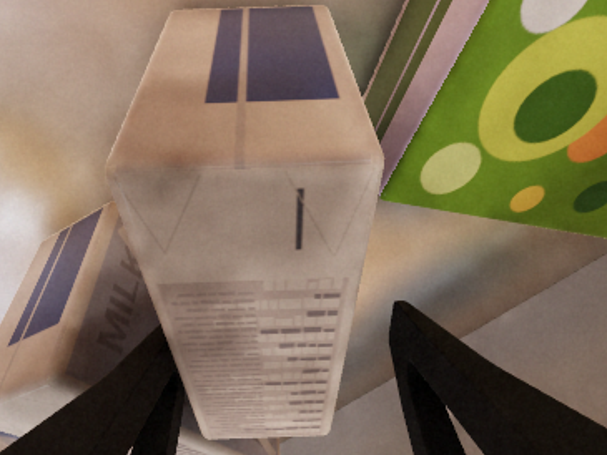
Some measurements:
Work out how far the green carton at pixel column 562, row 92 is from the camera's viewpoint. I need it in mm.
84 mm.
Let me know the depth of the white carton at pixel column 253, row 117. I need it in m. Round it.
0.06 m.
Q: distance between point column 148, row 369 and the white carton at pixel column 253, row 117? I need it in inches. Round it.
2 in.
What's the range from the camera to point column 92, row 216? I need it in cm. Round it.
14 cm.
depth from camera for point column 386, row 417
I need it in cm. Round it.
25 cm.
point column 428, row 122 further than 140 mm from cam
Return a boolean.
False
